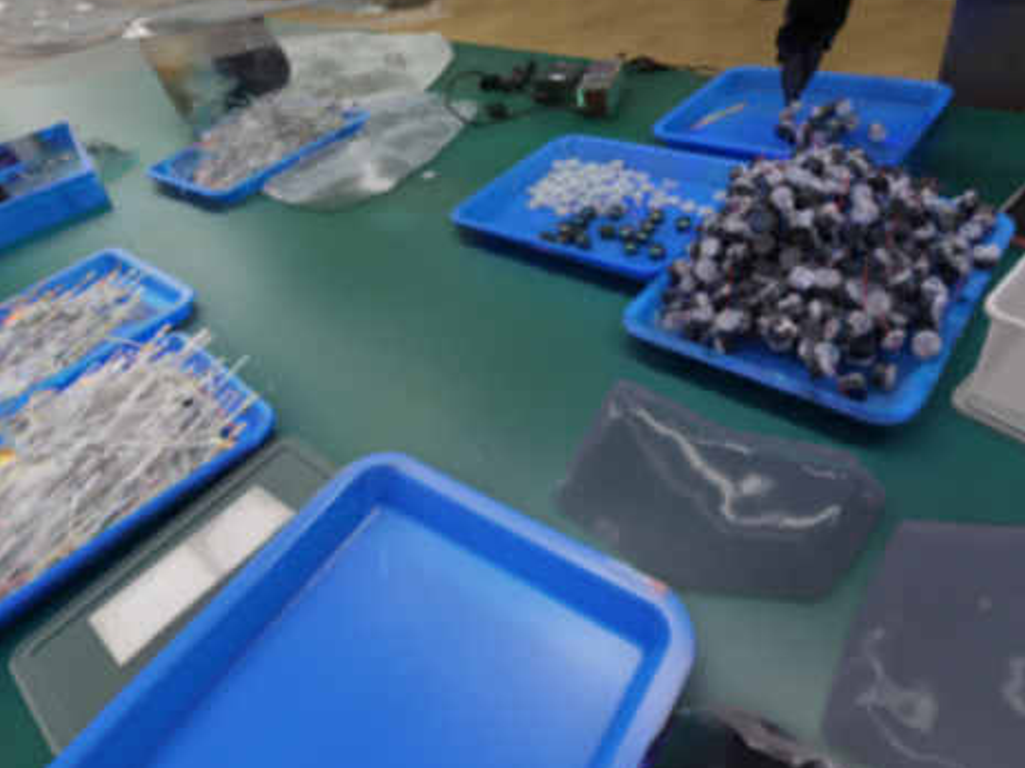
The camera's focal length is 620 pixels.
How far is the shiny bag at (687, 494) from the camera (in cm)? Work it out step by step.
Actual size ≈ 20.9 cm
Edges: (572, 457), (858, 550)
Apparent size = √((858 − 572)² + (550 − 457)²) = 301 px
Depth = focal length × actual size ÷ apparent size = 620 × 20.9 ÷ 301 = 43.0 cm
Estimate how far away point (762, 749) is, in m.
0.320
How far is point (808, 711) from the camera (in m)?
0.355
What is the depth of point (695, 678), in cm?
37.8
